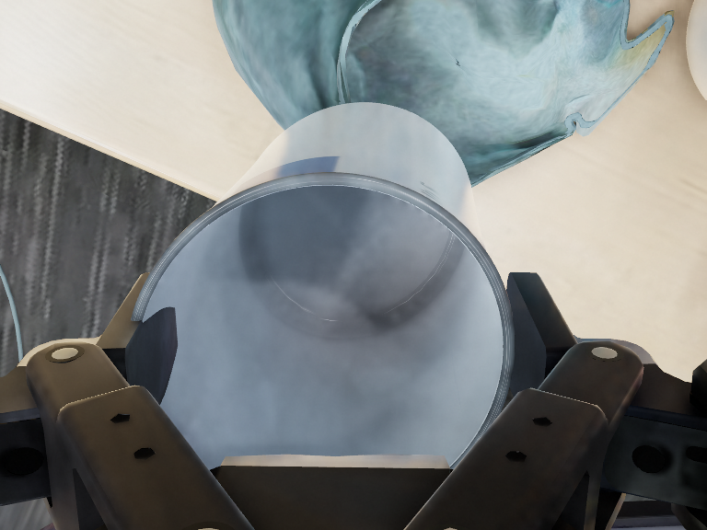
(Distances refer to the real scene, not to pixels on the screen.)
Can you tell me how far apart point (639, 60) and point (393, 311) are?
167 mm

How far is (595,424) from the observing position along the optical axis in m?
0.11

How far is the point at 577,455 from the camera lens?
0.331 ft

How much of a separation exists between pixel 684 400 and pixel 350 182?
2.47 inches

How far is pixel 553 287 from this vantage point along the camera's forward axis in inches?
15.11

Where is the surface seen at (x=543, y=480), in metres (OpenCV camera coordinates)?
(0.021, 0.024, 0.095)

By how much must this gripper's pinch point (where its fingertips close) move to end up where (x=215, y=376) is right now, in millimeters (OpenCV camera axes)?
(-29, 18, 11)

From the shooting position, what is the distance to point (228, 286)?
222 mm

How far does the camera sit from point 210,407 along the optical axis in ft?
0.61

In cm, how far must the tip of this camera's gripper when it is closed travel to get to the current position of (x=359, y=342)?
6.0

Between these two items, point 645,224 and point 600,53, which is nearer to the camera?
point 600,53

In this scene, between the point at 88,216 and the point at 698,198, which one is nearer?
the point at 698,198

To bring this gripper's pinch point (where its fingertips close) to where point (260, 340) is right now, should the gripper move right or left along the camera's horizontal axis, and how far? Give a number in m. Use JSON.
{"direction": "left", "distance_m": 0.022}

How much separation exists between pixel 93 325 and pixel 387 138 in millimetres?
1391

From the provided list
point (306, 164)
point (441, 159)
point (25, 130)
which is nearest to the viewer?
point (306, 164)

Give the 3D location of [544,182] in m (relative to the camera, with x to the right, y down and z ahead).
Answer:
(0.083, -0.036, 0.364)

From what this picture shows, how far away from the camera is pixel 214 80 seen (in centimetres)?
35.0

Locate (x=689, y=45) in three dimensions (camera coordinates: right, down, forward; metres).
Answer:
(0.131, -0.086, 0.330)

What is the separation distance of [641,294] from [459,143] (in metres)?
0.11

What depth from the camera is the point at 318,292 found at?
247 mm

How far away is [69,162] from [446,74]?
1.14 m

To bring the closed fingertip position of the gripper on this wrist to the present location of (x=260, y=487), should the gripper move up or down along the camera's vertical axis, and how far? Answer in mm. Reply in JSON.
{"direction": "down", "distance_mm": 20}

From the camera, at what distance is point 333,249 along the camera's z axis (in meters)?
0.24

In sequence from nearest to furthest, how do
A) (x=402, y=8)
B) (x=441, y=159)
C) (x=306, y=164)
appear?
(x=306, y=164), (x=441, y=159), (x=402, y=8)

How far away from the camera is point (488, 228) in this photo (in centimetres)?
37.3

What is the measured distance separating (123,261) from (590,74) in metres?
1.20
